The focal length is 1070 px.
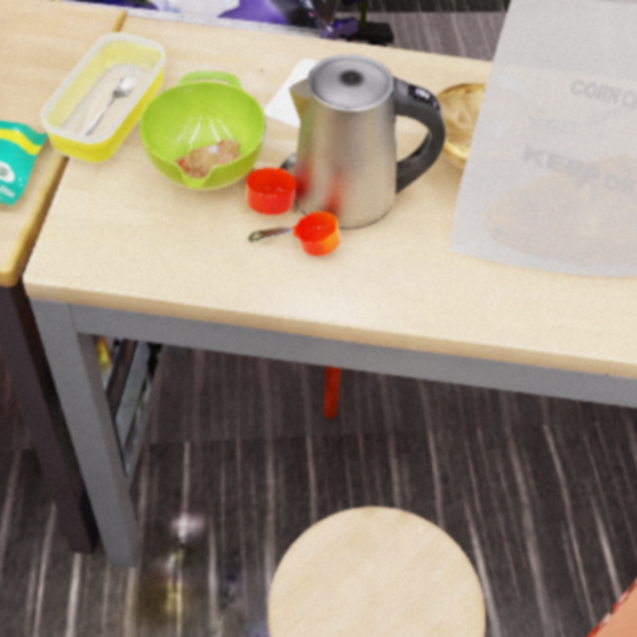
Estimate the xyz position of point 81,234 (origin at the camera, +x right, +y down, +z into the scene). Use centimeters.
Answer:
(-34.1, -12.1, 155.4)

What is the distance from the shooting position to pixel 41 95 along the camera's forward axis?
5.652ft

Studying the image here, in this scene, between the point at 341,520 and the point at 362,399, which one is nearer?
the point at 341,520

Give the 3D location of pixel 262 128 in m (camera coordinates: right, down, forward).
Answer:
(-0.085, -0.287, 1.606)

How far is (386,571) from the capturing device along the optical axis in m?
1.593

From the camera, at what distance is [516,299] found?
1.509m

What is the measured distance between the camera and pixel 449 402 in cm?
253.5

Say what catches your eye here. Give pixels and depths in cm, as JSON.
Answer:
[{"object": "silver electric kettle", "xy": [337, 95], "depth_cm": 142.4}, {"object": "red measuring cup", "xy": [263, 189], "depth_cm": 161.1}, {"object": "translucent plastic bag", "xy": [600, 186], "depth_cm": 143.2}, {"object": "stool", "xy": [387, 629], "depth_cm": 154.1}]

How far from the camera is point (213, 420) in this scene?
248.5 centimetres

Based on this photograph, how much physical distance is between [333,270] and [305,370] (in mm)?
1064

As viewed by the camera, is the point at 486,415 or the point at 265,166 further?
the point at 486,415

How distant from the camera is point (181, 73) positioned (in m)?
1.766

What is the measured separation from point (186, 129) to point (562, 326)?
647 mm

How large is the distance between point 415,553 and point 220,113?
0.732 metres

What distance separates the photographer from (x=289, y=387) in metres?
2.544

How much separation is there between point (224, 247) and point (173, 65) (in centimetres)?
40.7

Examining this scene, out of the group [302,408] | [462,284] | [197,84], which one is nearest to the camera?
[462,284]

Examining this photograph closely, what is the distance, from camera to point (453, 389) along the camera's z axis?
8.388 ft
